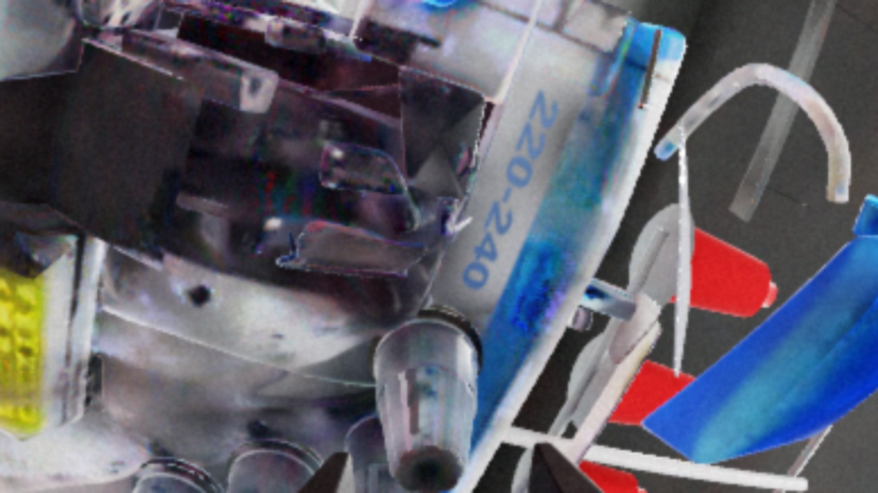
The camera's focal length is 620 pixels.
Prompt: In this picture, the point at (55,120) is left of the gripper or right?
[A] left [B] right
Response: [A] left

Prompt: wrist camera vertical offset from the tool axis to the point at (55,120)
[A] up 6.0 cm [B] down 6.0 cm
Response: [A] up 6.0 cm

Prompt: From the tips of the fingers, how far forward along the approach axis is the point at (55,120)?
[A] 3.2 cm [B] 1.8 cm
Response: [A] 3.2 cm

